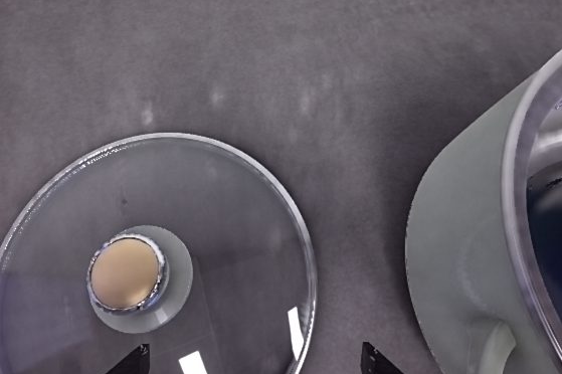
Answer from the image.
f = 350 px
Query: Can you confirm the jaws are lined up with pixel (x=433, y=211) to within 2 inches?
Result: No
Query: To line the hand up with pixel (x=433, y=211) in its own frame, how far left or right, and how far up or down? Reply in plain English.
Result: Go 4.0 inches to the right and 1.0 inches up.
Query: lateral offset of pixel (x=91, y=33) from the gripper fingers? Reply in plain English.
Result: Best guess: 6.4 inches to the left.
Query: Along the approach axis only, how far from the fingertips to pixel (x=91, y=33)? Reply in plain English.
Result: About 10.5 inches.
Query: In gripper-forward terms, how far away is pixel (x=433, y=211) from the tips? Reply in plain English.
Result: Looks like 3.3 inches.
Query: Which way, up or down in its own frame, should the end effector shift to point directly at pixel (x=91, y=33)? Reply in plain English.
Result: In the tool frame, the vertical direction toward pixel (x=91, y=33) is up.
